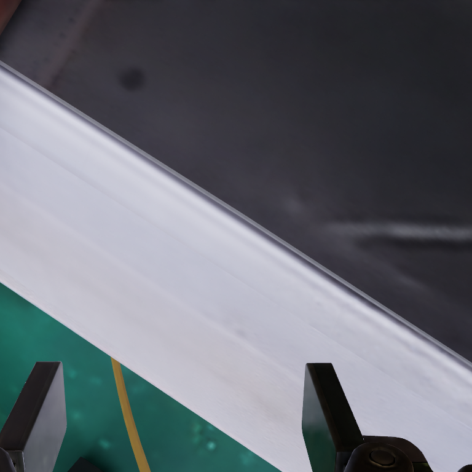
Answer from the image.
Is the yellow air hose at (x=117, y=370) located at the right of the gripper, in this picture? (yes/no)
no
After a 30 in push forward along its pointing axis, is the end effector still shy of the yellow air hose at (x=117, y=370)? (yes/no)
no
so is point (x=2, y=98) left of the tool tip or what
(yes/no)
yes
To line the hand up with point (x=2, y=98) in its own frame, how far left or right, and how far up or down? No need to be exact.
To center point (x=2, y=98) on the tool axis, the gripper moves 0.08 m to the left and 0.07 m up.
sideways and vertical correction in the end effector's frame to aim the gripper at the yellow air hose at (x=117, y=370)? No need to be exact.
Go 0.07 m to the left and 0.21 m down.
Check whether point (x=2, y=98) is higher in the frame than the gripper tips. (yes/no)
Yes.
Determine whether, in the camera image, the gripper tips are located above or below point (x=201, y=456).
In the camera image, the gripper tips are above point (x=201, y=456).
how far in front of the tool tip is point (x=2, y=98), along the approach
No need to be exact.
Something like 0.12 m.
